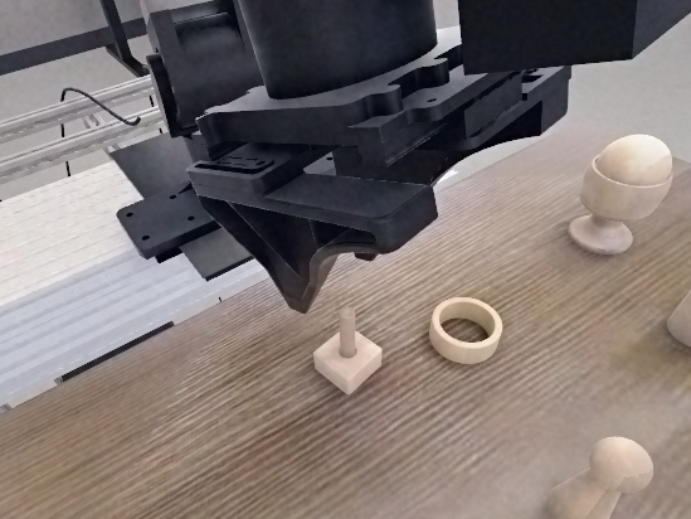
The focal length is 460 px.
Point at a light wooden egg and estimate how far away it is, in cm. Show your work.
Position in the image: (623, 166)
Edges: (633, 134), (633, 184)
Apparent size = 184 - 134 = 50 px
Real size ≈ 3.2 cm
Depth = focal length * real size / apparent size = 460 * 3.2 / 50 = 29.4 cm
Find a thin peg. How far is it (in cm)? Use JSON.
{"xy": [346, 334], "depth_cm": 25.3}
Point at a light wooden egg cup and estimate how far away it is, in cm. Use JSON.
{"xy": [606, 216], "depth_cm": 30.7}
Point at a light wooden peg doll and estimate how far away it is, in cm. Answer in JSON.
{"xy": [578, 513], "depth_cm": 20.0}
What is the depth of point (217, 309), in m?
0.326
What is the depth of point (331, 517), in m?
0.224
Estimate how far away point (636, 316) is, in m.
0.289
